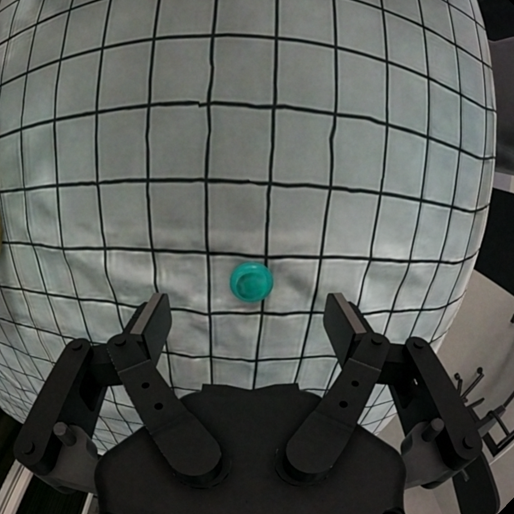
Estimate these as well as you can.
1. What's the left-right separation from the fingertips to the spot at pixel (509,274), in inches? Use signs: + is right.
15.2
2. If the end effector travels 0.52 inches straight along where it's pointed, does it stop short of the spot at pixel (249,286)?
Yes
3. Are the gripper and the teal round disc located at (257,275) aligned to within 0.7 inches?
Yes
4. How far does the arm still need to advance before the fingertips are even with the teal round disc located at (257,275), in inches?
1.0
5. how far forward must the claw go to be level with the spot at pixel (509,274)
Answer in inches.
2.9
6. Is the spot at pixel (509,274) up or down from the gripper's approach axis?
down
